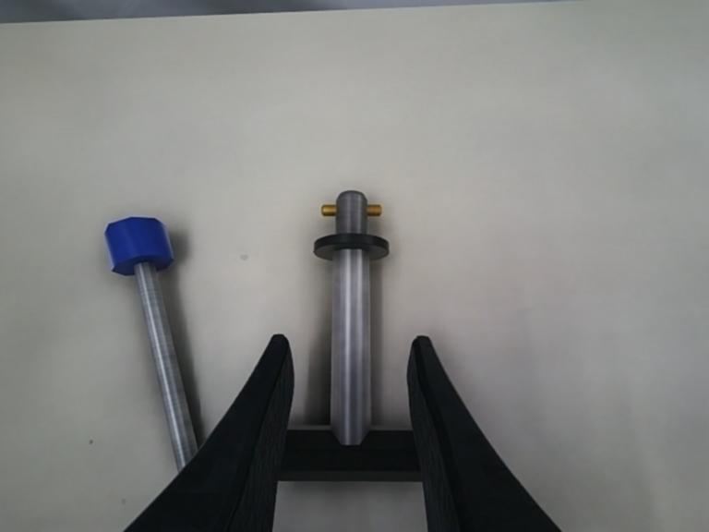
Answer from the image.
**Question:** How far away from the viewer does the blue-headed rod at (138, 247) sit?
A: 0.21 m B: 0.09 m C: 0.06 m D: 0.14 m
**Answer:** D

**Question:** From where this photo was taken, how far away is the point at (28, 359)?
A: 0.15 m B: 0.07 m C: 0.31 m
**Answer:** A

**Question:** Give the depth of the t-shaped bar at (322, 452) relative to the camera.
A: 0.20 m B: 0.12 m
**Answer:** B

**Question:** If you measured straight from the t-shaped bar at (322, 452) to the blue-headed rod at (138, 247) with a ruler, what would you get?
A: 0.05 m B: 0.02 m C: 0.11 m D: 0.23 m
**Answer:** C

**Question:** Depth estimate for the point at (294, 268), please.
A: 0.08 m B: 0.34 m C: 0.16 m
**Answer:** C

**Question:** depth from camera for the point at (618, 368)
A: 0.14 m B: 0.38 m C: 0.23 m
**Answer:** A

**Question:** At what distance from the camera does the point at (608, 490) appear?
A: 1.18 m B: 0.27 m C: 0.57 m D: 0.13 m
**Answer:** D

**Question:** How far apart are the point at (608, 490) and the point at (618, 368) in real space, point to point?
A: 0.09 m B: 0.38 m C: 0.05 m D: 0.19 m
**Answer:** C

